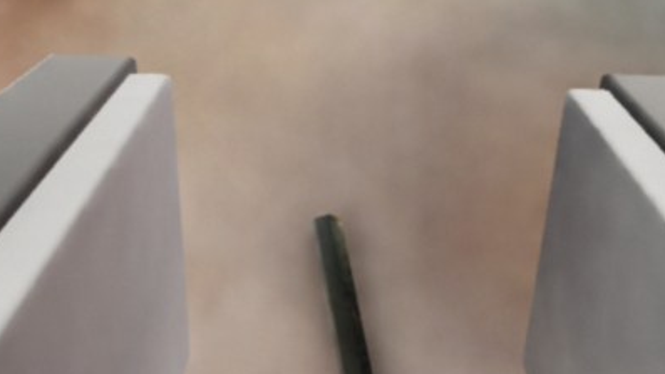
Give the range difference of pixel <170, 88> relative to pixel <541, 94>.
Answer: -11.9 centimetres
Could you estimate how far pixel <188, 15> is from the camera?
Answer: 21.4 centimetres
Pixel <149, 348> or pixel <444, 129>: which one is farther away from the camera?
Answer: pixel <444, 129>
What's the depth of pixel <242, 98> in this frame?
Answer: 20.0 centimetres
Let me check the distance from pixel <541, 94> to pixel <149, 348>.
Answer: 14.1 centimetres
